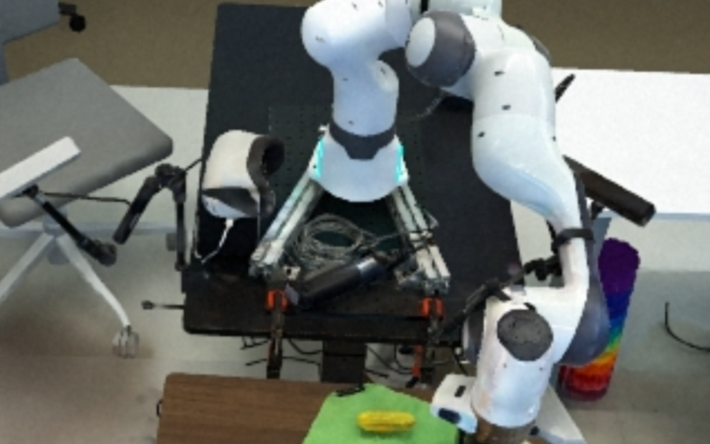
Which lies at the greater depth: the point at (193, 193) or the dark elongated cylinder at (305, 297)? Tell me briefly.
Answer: Probably the point at (193, 193).
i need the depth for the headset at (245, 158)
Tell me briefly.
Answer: Around 1.98 metres.
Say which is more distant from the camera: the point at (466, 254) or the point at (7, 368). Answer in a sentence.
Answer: The point at (7, 368) is further away.
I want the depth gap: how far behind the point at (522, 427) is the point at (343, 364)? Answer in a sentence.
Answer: The point at (343, 364) is farther by 0.67 metres.
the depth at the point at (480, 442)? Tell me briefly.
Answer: Depth: 1.49 metres.
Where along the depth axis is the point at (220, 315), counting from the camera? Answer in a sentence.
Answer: I'd estimate 1.96 metres.
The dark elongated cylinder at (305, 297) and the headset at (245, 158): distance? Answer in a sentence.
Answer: My estimate is 0.26 metres.
